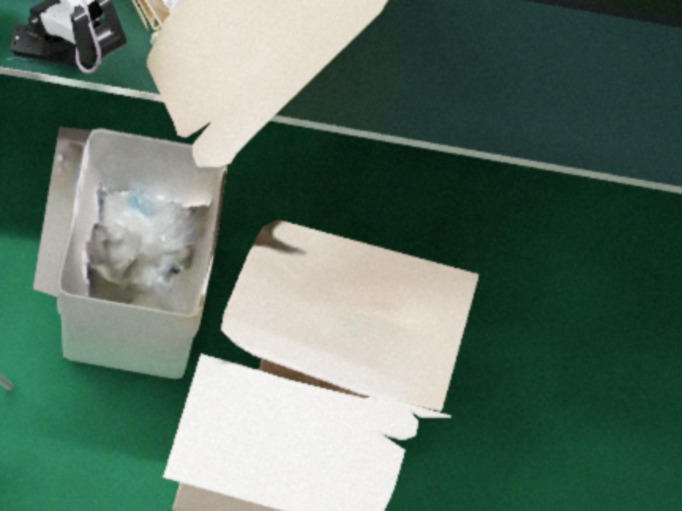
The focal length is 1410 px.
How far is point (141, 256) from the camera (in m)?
3.657
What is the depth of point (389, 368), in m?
3.461
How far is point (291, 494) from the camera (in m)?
3.363
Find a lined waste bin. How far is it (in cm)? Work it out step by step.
Location: (138, 248)
Endpoints: (41, 237), (211, 266)
Size in the image = sqrt((211 - 41)^2 + (266 - 237)^2) = 172 px
Real size ≈ 42.3 cm
Distance from the camera = focal length * real size / size in the image = 1410 * 42.3 / 172 = 346.8 cm
